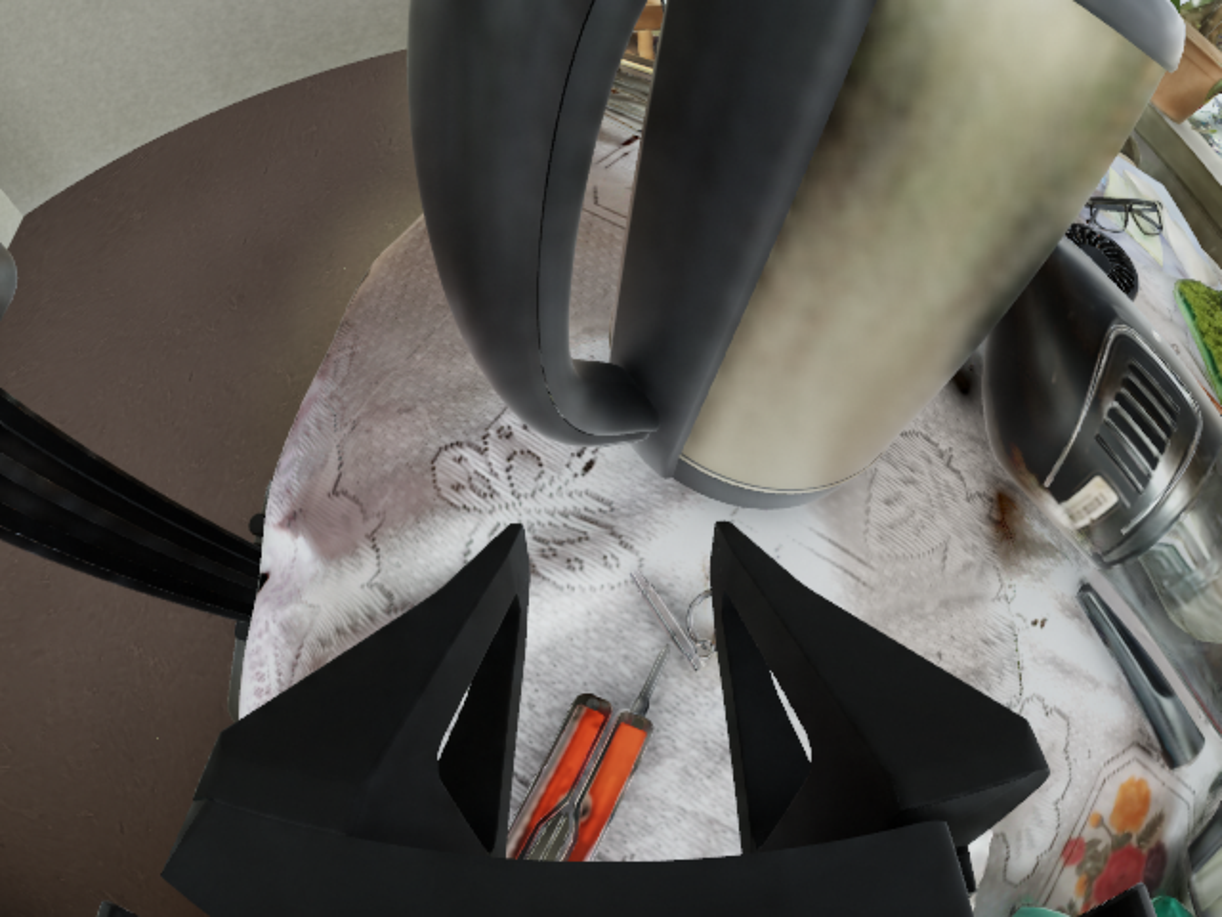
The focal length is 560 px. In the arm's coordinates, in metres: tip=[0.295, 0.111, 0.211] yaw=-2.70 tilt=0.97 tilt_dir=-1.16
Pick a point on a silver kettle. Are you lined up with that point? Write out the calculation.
Silver kettle: at (770, 197)
Spot straight below the gripper: (603, 614)
Error right in the image ≈ 0.029 m
Error up in the image ≈ 0.059 m
Image right, in the arm's axes = (cos(yaw), sin(yaw)) = (cos(-2.70), sin(-2.70)) = (-0.904, -0.427)
Image up, in the arm's axes = (-sin(yaw), cos(yaw)) = (0.427, -0.904)
Move = error right * image right + error up * image up = 0.029 * (-0.904, -0.427) + 0.059 * (0.427, -0.904) = (-0.001, -0.066) m
New position = tip + move = (0.295, 0.111) + (-0.001, -0.066) = (0.294, 0.045) m
Length of the move = sqrt((-0.001)^2 + (-0.066)^2) = 0.066 m
Lined up (within 0.02 m)? 0.066 >= 0.02, so no
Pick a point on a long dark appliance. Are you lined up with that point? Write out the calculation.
Long dark appliance: at (1091, 379)
Spot straight below the gripper: (603, 614)
Error right in the image ≈ 0.199 m
Error up in the image ≈ 0.067 m
Image right, in the arm's axes = (cos(yaw), sin(yaw)) = (cos(-2.70), sin(-2.70)) = (-0.904, -0.427)
Image up, in the arm's axes = (-sin(yaw), cos(yaw)) = (0.427, -0.904)
Move = error right * image right + error up * image up = 0.199 * (-0.904, -0.427) + 0.067 * (0.427, -0.904) = (-0.151, -0.146) m
New position = tip + move = (0.295, 0.111) + (-0.151, -0.146) = (0.144, -0.035) m
Length of the move = sqrt((-0.151)^2 + (-0.146)^2) = 0.210 m
Lined up (within 0.02 m)? 0.210 >= 0.02, so no
